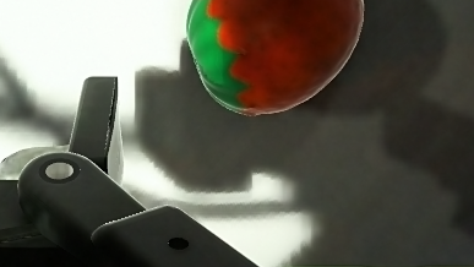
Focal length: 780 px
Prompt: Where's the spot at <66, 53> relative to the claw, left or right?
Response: left

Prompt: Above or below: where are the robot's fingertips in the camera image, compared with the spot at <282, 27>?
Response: below

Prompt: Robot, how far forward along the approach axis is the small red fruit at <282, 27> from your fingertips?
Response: 3 cm

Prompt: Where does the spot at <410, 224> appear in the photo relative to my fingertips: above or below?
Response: below

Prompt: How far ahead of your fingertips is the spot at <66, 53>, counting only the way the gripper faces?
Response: 7 cm

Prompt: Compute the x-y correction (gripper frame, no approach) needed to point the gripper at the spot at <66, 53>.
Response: 6 cm to the left; 2 cm down

